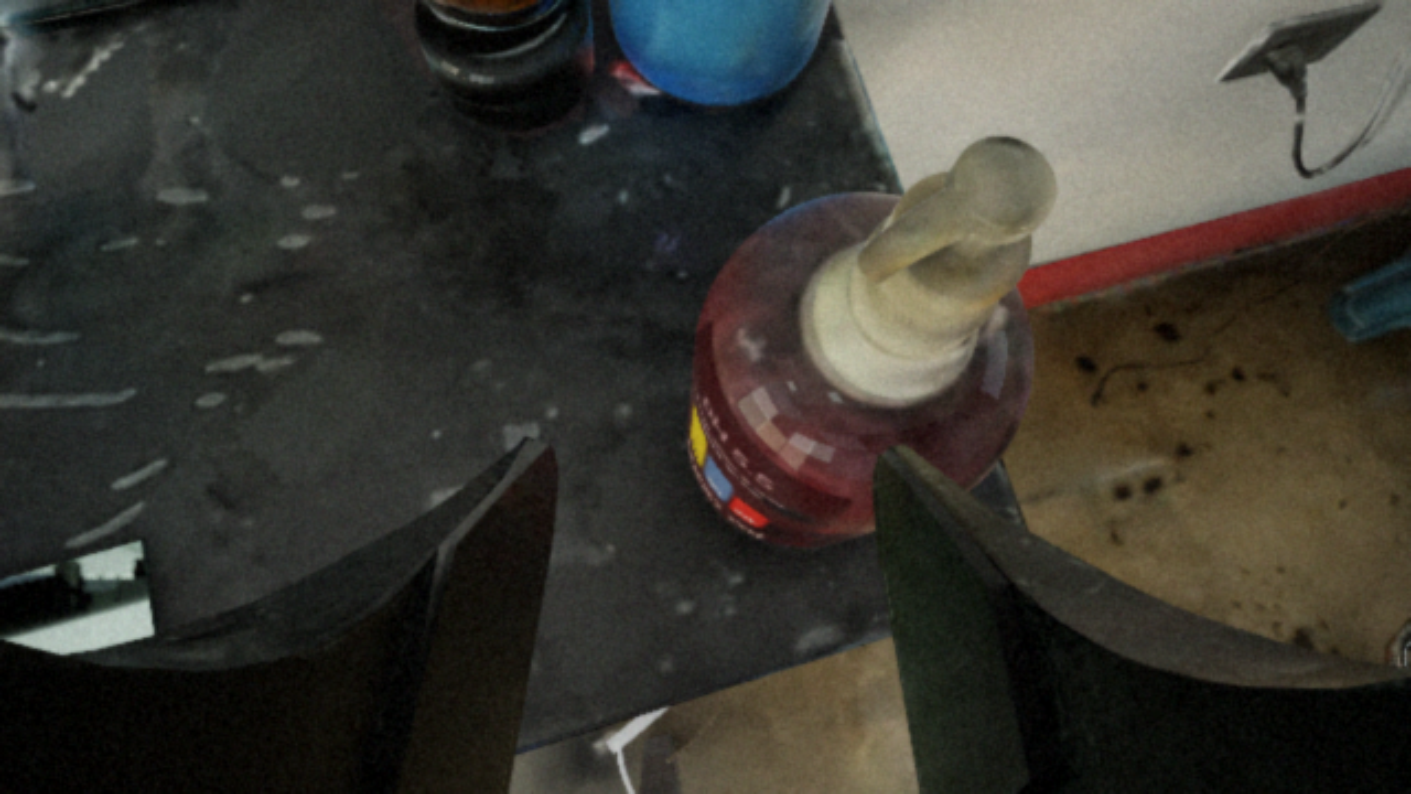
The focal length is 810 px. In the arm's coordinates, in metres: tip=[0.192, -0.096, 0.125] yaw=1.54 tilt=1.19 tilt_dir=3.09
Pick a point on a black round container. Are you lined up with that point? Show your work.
Black round container: pixel (541, 23)
Where the gripper would land, going straight down: (678, 539)
Gap right in the image ≈ -0.066 m
Gap up in the image ≈ 0.218 m
Image right, in the arm's axes = (cos(yaw), sin(yaw)) = (cos(1.54), sin(1.54)) = (0.031, 1.000)
Image up, in the arm's axes = (-sin(yaw), cos(yaw)) = (-1.000, 0.031)
Move = gap right × image right + gap up × image up = -0.066 × (0.031, 1.000) + 0.218 × (-1.000, 0.031) = (-0.220, -0.059) m
Goal = tip + move = (0.192, -0.096) + (-0.220, -0.059) = (-0.028, -0.155) m
Length of the move = √((-0.220)² + (-0.059)²) = 0.228 m
Lined up (within 0.02 m)? 0.228 ≥ 0.02, so no
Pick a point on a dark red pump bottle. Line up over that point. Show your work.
Dark red pump bottle: pixel (900, 305)
Where the gripper would land, going straight down: (678, 539)
Gap right in the image ≈ 0.041 m
Gap up in the image ≈ 0.034 m
Image right, in the arm's axes = (cos(yaw), sin(yaw)) = (cos(1.54), sin(1.54)) = (0.031, 1.000)
Image up, in the arm's axes = (-sin(yaw), cos(yaw)) = (-1.000, 0.031)
Move = gap right × image right + gap up × image up = 0.041 × (0.031, 1.000) + 0.034 × (-1.000, 0.031) = (-0.033, 0.042) m
Goal = tip + move = (0.192, -0.096) + (-0.033, 0.042) = (0.159, -0.054) m
Length of the move = √((-0.033)² + 0.042²) = 0.053 m
Lined up already (within 0.02 m)? 0.053 ≥ 0.02, so no
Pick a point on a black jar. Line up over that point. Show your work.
Black jar: pixel (558, 62)
Where the gripper would land, going straight down: (678, 539)
Gap right in the image ≈ -0.058 m
Gap up in the image ≈ 0.205 m
Image right, in the arm's axes = (cos(yaw), sin(yaw)) = (cos(1.54), sin(1.54)) = (0.031, 1.000)
Image up, in the arm's axes = (-sin(yaw), cos(yaw)) = (-1.000, 0.031)
Move = gap right × image right + gap up × image up = -0.058 × (0.031, 1.000) + 0.205 × (-1.000, 0.031) = (-0.207, -0.052) m
Goal = tip + move = (0.192, -0.096) + (-0.207, -0.052) = (-0.015, -0.148) m
Length of the move = √((-0.207)² + (-0.052)²) = 0.213 m
Lined up already (within 0.02 m)? 0.213 ≥ 0.02, so no
